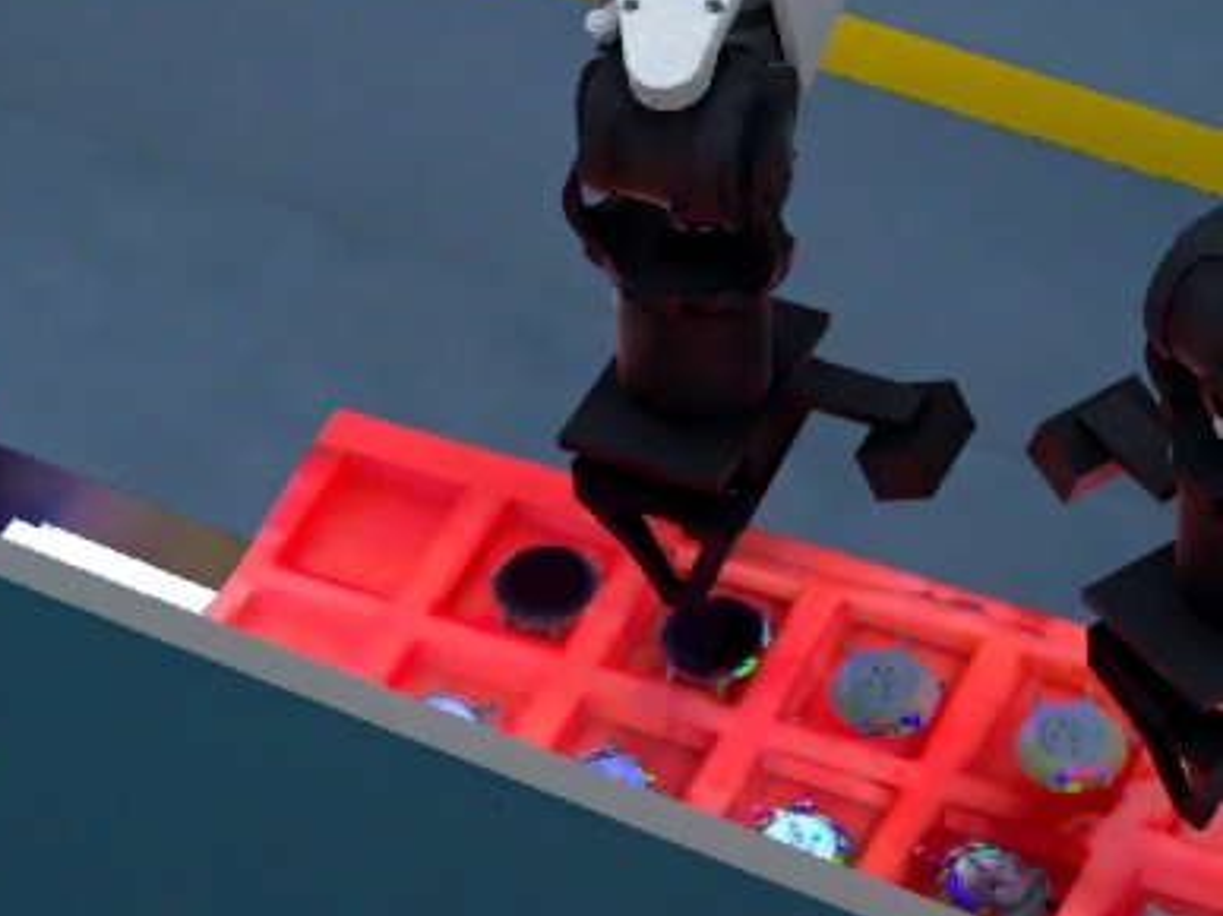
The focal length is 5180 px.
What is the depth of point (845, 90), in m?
3.593
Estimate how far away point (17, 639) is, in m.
1.470
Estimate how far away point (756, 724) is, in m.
1.994
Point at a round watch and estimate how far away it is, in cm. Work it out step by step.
Pixel: (883, 680)
Edge pixels: (841, 668), (938, 707)
Size in pixels = sqrt((938 - 841)**2 + (707 - 668)**2) = 105 px
True size ~ 4.1 cm
Depth = focal length * true size / size in pixels = 5180 * 4.1 / 105 = 202.3 cm
